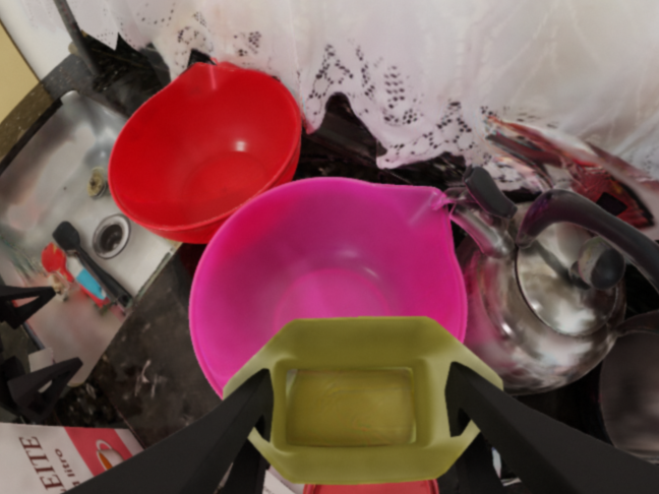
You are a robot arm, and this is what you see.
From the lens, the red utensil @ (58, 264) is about 549 mm away.
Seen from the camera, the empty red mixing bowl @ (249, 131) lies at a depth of 415 mm.
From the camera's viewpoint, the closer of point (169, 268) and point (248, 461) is point (248, 461).
